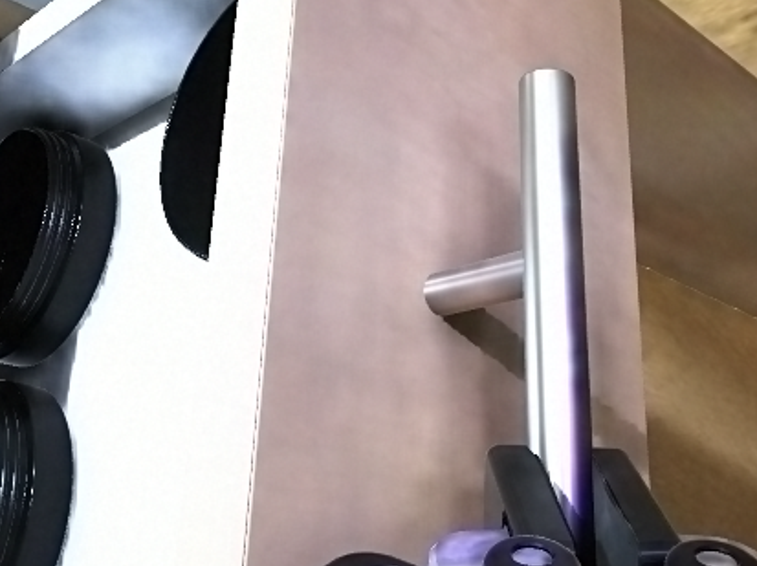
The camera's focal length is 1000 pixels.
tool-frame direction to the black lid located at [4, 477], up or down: down
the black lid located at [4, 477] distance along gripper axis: 6.3 inches
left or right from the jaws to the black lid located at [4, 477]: left
